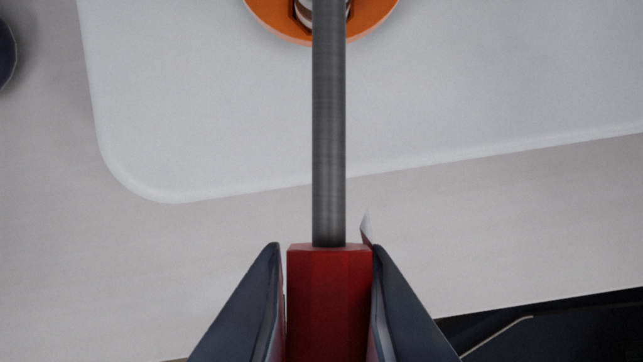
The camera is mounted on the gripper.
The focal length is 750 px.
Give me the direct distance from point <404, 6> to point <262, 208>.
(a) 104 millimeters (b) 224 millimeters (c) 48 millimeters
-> (a)
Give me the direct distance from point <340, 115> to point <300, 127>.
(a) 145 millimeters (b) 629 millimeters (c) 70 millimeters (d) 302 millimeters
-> (a)
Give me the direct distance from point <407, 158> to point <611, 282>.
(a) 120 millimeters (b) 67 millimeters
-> (a)
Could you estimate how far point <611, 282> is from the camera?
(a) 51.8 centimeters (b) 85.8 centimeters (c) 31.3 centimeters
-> (c)
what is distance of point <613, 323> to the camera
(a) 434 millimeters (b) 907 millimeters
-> (b)
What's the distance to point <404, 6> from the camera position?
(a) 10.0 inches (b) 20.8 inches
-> (a)
